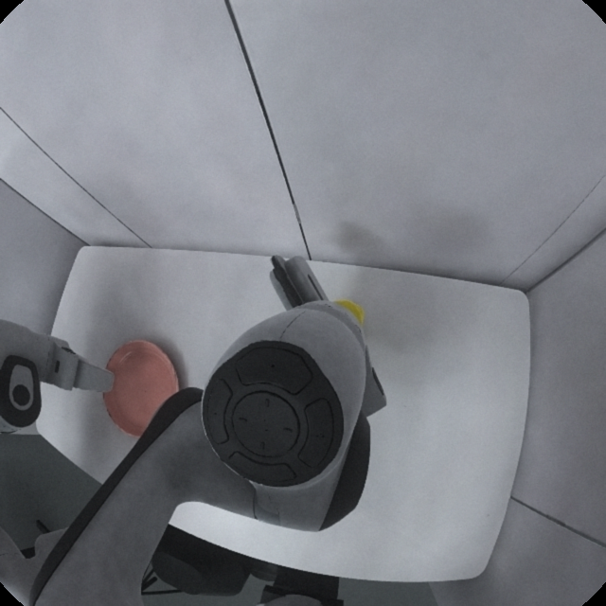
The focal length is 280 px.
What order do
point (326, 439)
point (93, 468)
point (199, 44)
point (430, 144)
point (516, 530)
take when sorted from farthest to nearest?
point (93, 468) > point (516, 530) > point (430, 144) > point (199, 44) > point (326, 439)

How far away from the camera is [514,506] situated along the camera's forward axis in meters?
0.308

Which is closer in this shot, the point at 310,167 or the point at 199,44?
the point at 199,44

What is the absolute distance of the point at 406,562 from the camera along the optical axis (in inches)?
12.97

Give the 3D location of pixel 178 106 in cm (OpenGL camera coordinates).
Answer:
(-13.1, 20.6, -22.8)

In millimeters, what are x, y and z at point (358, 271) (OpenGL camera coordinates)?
(102, 58, -514)

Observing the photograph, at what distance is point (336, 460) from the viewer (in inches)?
4.54

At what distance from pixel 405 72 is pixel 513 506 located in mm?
635

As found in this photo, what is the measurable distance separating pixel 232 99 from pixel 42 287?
806 millimetres

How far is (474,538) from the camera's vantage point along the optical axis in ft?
1.051

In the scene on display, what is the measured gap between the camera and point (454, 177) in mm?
271

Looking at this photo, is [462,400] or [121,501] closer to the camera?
[121,501]

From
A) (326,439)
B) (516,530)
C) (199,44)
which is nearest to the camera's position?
(326,439)

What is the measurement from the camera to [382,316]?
481 mm

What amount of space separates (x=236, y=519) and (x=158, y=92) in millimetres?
638

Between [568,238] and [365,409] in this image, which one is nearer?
[365,409]

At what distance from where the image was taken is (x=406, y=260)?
18.98 inches

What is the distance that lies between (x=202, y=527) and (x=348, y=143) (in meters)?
0.658

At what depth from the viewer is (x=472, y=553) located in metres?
0.309

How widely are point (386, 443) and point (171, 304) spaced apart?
49.2 centimetres

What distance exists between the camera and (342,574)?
0.340 meters

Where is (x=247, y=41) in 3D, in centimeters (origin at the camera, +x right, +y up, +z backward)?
(-4.5, 21.2, -15.7)

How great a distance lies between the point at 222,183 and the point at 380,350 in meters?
0.360
